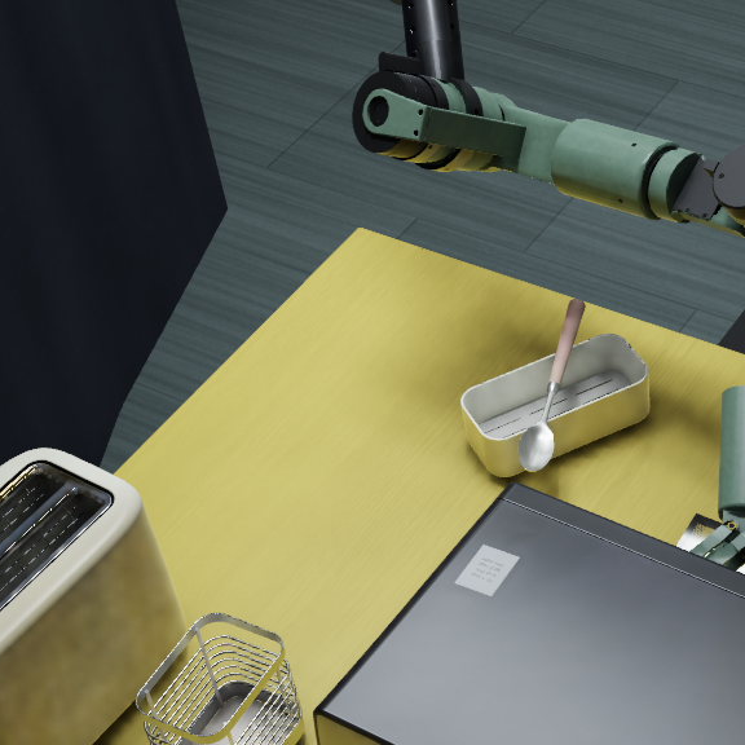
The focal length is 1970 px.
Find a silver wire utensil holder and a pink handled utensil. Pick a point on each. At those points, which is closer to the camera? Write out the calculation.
Silver wire utensil holder: at (230, 723), depth ≈ 135.5 cm
Pink handled utensil: at (532, 448), depth ≈ 160.2 cm
Compare the depths: 135.5 < 160.2
Closer to the camera: silver wire utensil holder
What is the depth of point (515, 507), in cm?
135.3
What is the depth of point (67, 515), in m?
1.451
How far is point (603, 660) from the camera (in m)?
1.248
